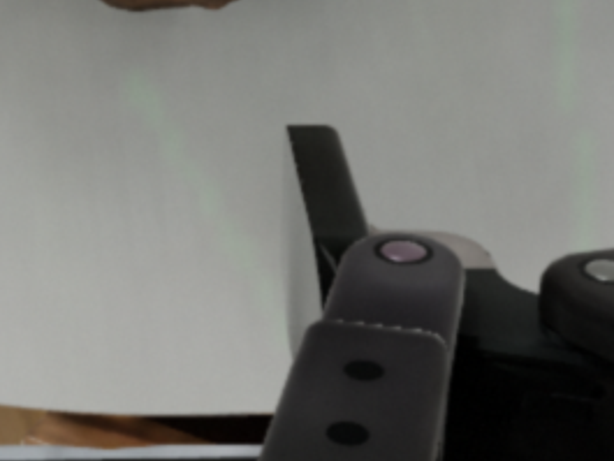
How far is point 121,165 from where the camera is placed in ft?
1.505

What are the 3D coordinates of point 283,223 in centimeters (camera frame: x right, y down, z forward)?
(-0.3, -0.1, 18.2)

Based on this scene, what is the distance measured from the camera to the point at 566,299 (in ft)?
0.436

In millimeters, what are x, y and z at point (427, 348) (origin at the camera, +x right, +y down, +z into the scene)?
(9, 9, 115)

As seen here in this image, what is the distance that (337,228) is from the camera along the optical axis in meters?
0.150

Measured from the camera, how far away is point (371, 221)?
1.420ft

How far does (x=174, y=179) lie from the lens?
0.453m

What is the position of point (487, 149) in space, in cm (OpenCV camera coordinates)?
(5.0, -2.3, 40.8)

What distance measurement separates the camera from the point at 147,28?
431 millimetres

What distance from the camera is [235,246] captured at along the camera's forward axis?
1.497 feet

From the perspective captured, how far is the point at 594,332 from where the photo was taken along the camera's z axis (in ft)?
0.429

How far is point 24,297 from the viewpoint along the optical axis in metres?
0.501
